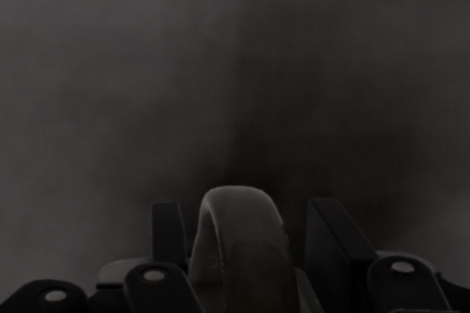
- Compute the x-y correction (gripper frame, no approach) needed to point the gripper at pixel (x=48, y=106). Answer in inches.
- It's 2.1 inches left and 1.0 inches up.
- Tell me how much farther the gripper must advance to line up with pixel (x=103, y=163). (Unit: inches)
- Roughly 1.5 inches.
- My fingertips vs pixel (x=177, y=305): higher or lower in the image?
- In the image, the fingertips appear higher than pixel (x=177, y=305).
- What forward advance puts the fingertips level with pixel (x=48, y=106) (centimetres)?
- It's 3.7 centimetres.
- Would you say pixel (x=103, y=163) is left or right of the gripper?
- Looks like left.
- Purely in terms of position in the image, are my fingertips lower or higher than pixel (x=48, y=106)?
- The fingertips are lower in the image.
